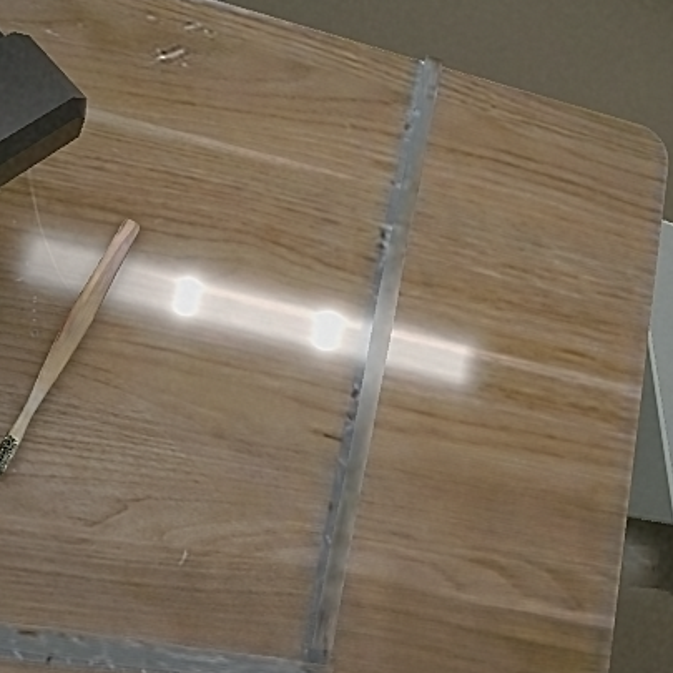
For the spot at pixel 587,15 versus the spot at pixel 27,662, closer to the camera is the spot at pixel 27,662.
For the wooden toothbrush seen at 88,304 versus the spot at pixel 555,117, closer to the camera is the wooden toothbrush seen at 88,304.
For the spot at pixel 270,437 versus the spot at pixel 607,54, closer to the camera is the spot at pixel 270,437.
